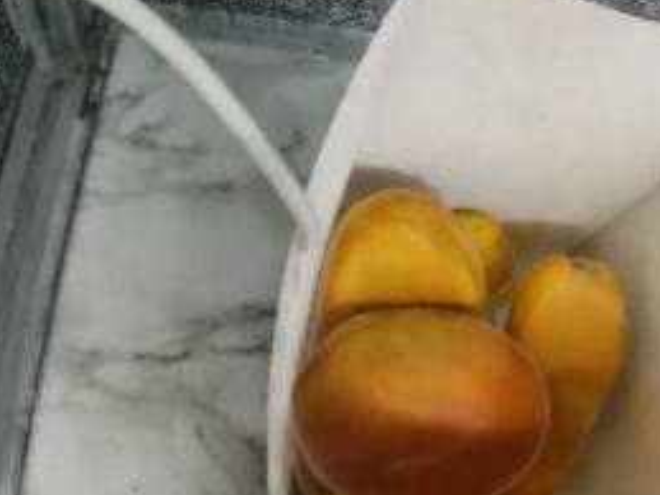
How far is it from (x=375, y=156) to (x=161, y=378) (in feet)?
0.635

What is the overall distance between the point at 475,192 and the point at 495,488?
0.110 m

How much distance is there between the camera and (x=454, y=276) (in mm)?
245

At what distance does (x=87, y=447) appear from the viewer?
0.361 metres

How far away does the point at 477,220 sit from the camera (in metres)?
0.286

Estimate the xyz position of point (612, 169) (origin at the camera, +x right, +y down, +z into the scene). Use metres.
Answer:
(0.099, -0.026, 0.241)

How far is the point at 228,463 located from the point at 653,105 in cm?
27.5

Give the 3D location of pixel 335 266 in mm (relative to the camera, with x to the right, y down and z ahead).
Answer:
(2, 7, 253)

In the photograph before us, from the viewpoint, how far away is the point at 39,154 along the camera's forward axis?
18.33 inches

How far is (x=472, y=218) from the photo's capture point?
28.5 centimetres

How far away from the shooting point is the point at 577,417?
28.4 centimetres

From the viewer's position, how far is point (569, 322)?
0.266 metres

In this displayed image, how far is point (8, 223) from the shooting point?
0.434 m

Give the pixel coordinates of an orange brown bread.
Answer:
(419, 442)
